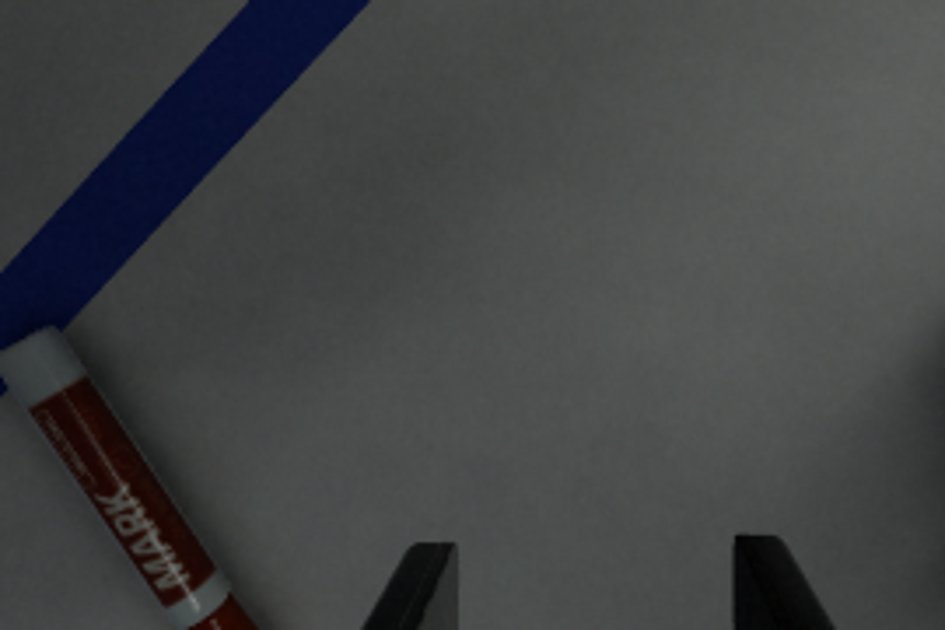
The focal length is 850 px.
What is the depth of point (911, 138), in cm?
23.8
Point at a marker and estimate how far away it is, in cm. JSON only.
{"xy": [68, 390], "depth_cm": 22.6}
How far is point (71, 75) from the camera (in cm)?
22.8
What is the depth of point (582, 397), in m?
0.246
